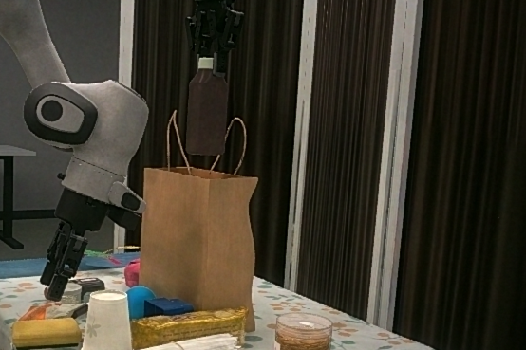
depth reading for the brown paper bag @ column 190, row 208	1.10 m
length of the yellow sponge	0.10 m
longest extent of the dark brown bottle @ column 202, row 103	0.14 m
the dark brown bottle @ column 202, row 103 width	0.07 m
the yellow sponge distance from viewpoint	1.01 m
